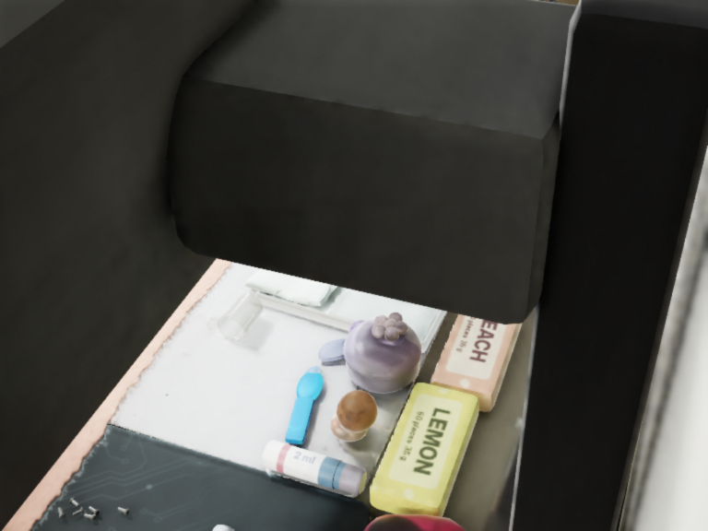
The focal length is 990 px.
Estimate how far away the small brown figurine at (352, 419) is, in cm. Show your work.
Actual size ≈ 3.1 cm
Endpoints: (342, 440), (366, 391)
Size in the image = √((366 - 342)² + (440 - 391)²) = 55 px
Depth = focal length × actual size / size in the image = 990 × 3.1 / 55 = 55.8 cm
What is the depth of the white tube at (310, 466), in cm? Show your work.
Actual size ≈ 5.7 cm
Endpoints: (263, 452), (365, 483)
Size in the image = √((365 - 263)² + (483 - 452)²) = 107 px
Depth = focal length × actual size / size in the image = 990 × 5.7 / 107 = 52.7 cm
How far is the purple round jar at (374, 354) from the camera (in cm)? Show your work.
Actual size ≈ 5.0 cm
Endpoints: (351, 324), (400, 389)
Size in the image = √((400 - 351)² + (389 - 324)²) = 81 px
Depth = focal length × actual size / size in the image = 990 × 5.0 / 81 = 61.1 cm
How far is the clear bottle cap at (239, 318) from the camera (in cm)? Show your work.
Actual size ≈ 3.2 cm
Endpoints: (225, 337), (256, 296)
Size in the image = √((256 - 225)² + (337 - 296)²) = 51 px
Depth = focal length × actual size / size in the image = 990 × 3.2 / 51 = 62.1 cm
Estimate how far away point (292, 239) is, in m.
0.30
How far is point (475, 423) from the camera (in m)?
0.56
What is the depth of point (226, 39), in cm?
28.8
